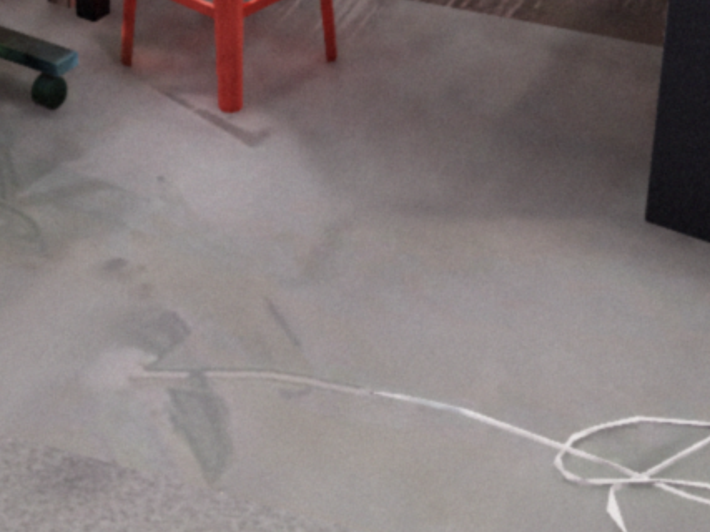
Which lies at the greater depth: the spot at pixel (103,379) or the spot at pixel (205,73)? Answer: spot at pixel (205,73)
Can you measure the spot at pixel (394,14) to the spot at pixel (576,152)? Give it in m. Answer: 0.61
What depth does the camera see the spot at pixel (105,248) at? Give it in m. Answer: 3.95
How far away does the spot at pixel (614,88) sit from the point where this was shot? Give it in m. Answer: 4.42
